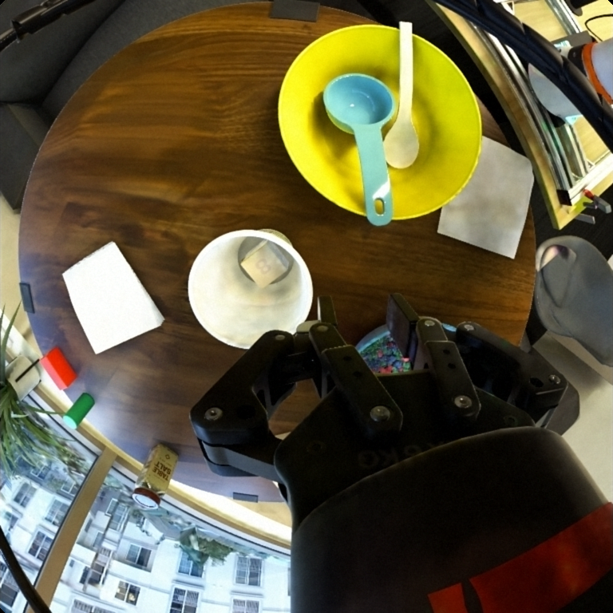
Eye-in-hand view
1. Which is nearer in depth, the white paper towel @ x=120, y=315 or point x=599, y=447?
The white paper towel @ x=120, y=315
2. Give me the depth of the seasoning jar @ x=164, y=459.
Roughly 39.9 centimetres
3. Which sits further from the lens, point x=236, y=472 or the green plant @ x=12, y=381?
The green plant @ x=12, y=381
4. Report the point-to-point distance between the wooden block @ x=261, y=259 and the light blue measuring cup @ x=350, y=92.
Roughly 18.4 centimetres
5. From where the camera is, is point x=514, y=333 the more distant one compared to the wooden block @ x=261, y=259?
Yes
